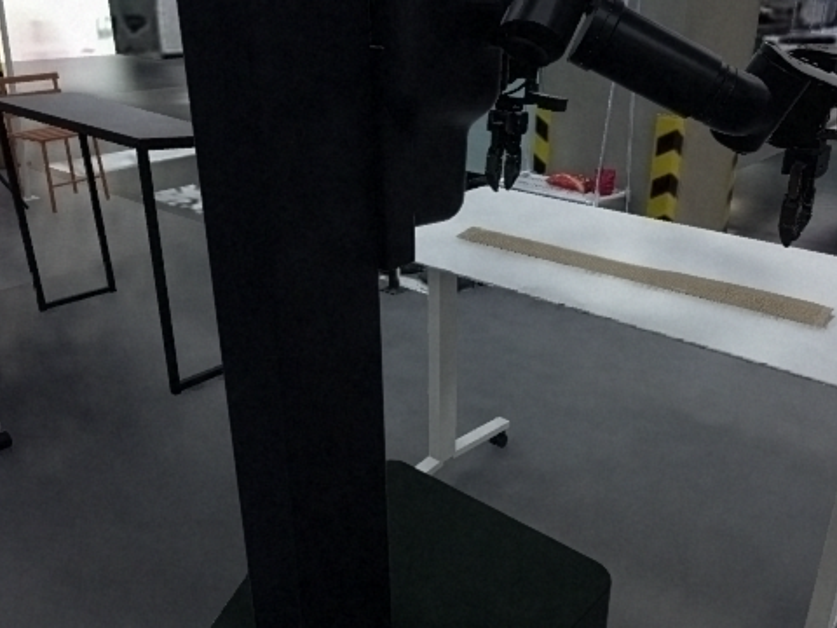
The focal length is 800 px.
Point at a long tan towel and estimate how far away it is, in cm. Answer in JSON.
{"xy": [689, 286], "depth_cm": 149.5}
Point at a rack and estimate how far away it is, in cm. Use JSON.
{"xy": [523, 182], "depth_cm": 363.6}
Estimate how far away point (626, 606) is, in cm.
184.3
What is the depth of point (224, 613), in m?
1.38
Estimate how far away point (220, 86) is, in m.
0.91
